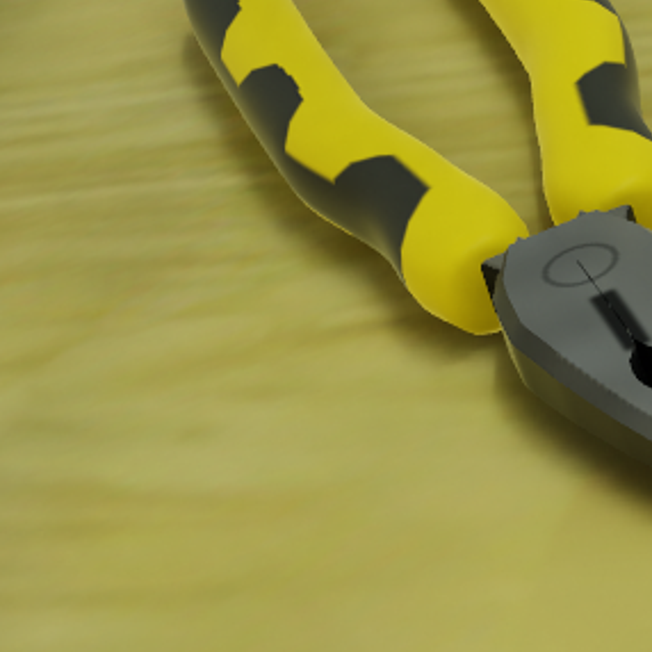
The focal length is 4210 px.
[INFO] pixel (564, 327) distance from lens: 51 centimeters
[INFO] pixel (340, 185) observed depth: 56 centimeters
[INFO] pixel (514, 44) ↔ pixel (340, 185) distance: 4 centimeters
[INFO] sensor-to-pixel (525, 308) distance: 51 centimeters
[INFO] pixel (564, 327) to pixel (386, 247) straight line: 4 centimeters
